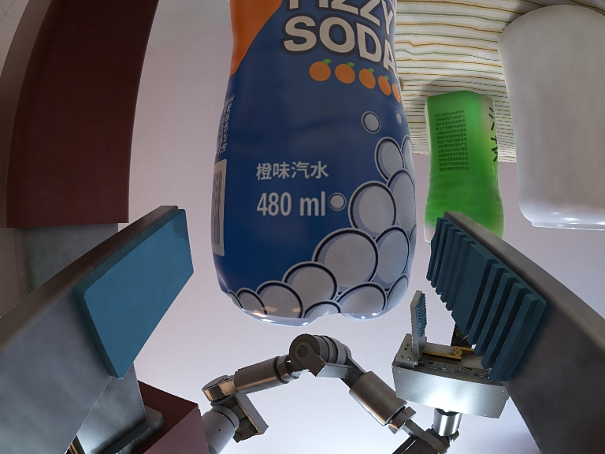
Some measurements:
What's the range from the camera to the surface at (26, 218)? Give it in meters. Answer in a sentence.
The surface at (26, 218) is at a depth of 0.148 m.
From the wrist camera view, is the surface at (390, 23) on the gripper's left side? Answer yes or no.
no
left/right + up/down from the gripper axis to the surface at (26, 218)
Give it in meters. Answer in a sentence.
In the gripper frame, pointing the fingers straight at the surface at (26, 218) calls for a shift of 0.210 m left and 0.011 m down.
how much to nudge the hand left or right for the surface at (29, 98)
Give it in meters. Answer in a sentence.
Lining my fingers up with the surface at (29, 98) takes a sideways move of 0.215 m left.
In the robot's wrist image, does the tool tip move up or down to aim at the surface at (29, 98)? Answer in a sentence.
Pointing the TCP at the surface at (29, 98) means moving it in the image up.
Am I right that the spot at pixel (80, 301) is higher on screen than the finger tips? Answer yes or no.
No.
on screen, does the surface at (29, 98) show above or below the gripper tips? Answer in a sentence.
The surface at (29, 98) appears above the gripper tips in the picture.
